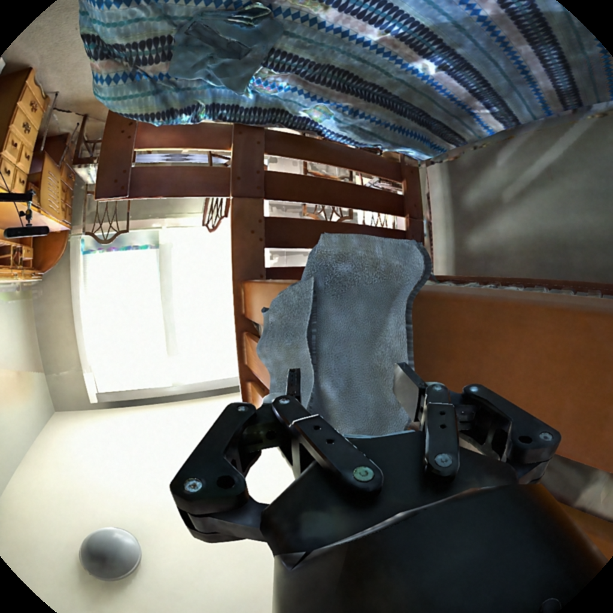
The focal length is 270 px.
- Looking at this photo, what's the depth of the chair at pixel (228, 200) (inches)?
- approximately 73.4 in
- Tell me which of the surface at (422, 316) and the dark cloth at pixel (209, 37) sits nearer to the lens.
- the surface at (422, 316)
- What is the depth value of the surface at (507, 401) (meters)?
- approximately 0.095 m
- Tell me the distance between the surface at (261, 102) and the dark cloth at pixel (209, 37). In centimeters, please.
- approximately 36.8 cm
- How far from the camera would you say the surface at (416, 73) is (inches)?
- approximately 23.6 in
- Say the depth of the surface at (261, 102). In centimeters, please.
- approximately 79.1 cm
